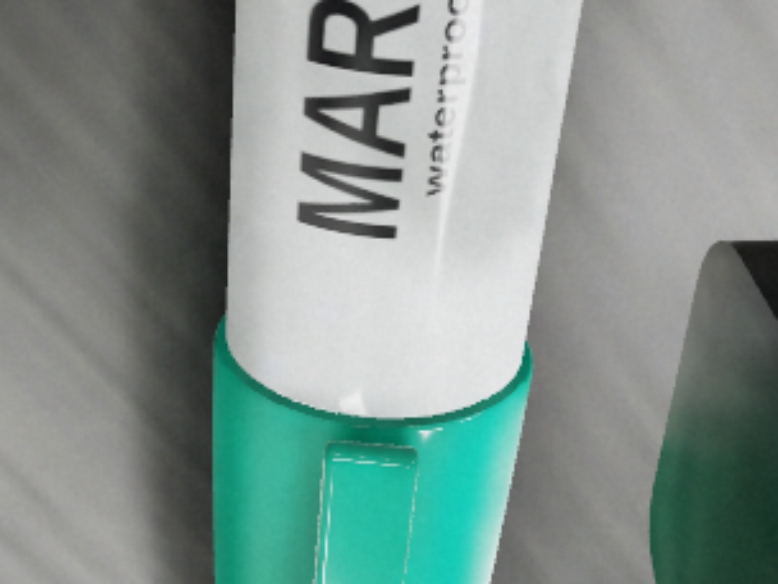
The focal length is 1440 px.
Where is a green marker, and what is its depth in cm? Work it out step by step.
Location: (354, 44)
Opposite edges: (233, 86), (565, 97)
Size in pixels = √((565 - 233)² + (97 - 86)²) = 332 px
Physical size ≈ 2.0 cm
Depth = focal length · physical size / size in pixels = 1440 · 2.0 / 332 = 8.7 cm
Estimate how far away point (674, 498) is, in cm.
7.5
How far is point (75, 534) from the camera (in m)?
0.124
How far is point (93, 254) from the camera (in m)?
0.109
